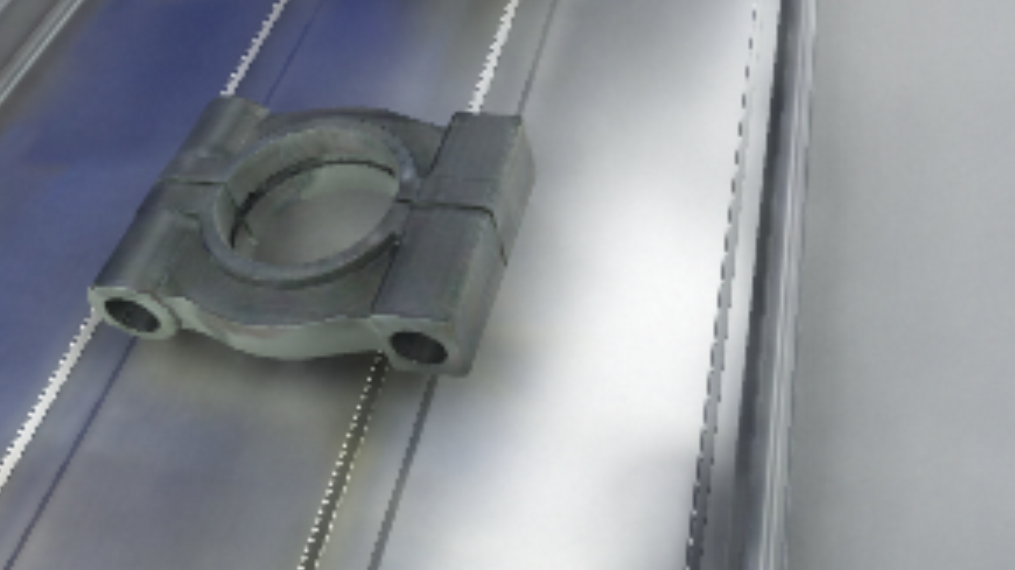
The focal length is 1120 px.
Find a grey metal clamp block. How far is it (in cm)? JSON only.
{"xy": [218, 204], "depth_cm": 15.3}
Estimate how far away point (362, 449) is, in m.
0.142
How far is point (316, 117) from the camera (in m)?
0.166
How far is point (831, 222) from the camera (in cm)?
16.5
